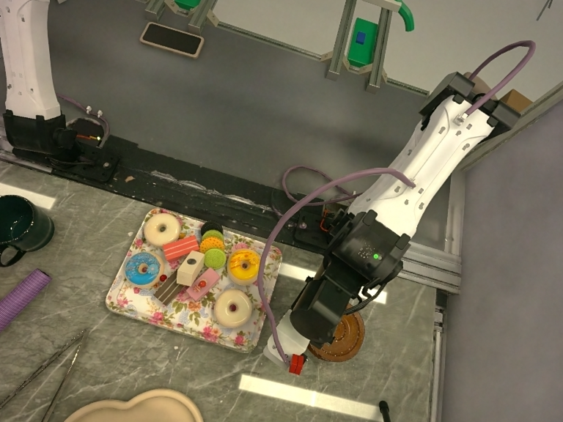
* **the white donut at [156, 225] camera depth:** 660 mm
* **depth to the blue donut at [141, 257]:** 633 mm
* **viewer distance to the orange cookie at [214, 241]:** 663 mm
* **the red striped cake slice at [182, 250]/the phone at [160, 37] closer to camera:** The red striped cake slice
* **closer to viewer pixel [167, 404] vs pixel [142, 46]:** Pixel [167, 404]
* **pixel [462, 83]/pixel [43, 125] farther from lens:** Pixel [43, 125]
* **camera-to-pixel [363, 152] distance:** 836 mm
